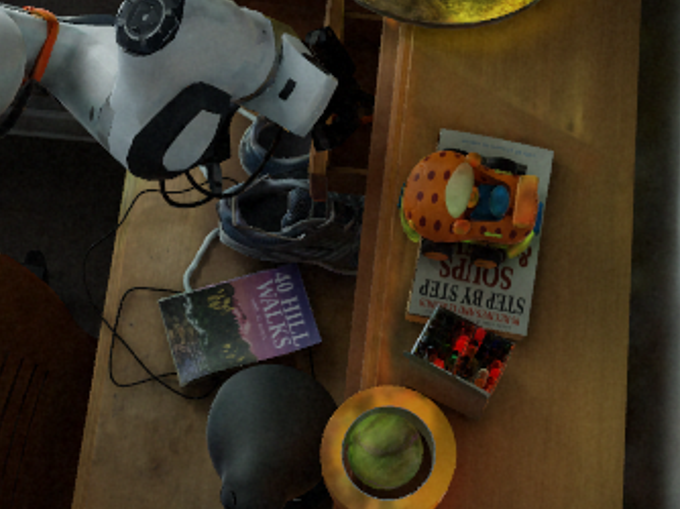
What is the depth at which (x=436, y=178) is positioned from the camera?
4.096 feet

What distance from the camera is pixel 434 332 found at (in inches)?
46.91

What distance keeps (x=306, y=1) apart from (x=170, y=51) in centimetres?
62.4

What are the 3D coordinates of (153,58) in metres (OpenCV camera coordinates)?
(-0.158, -0.166, 1.230)

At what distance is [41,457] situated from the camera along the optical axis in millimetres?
1936

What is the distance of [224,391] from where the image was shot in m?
1.347

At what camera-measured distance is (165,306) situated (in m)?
1.696

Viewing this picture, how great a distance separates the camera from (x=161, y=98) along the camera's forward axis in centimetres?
126.2

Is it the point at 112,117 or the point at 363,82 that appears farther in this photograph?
the point at 363,82

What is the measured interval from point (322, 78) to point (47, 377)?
0.763 m

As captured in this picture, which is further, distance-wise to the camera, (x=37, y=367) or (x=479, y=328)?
(x=37, y=367)

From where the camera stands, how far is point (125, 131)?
127.6 centimetres

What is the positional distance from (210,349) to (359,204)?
23.9 cm

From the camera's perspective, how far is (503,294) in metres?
1.277

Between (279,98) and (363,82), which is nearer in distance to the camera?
(279,98)

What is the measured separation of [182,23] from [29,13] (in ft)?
0.485

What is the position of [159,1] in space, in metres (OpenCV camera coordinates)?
(-0.153, -0.216, 1.235)
